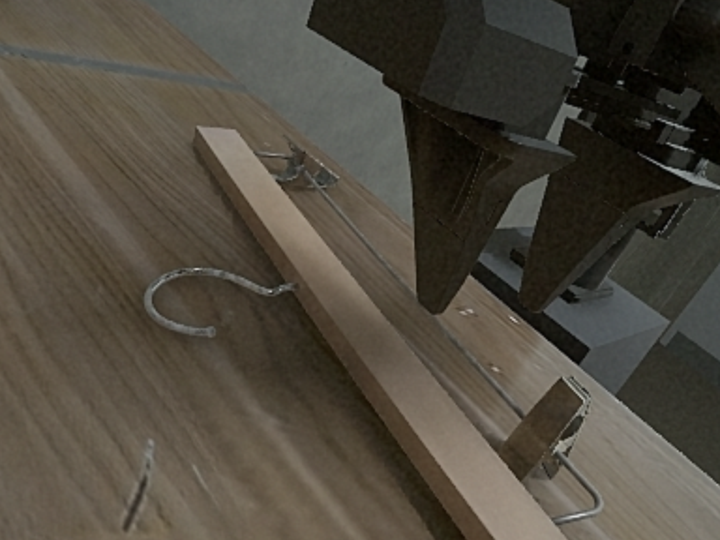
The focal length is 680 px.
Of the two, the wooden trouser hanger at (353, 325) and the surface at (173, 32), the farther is the surface at (173, 32).
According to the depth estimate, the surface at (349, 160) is 108.2 centimeters from the camera.
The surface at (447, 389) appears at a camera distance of 32.1 centimeters.
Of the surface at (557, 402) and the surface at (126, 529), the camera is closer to the surface at (126, 529).
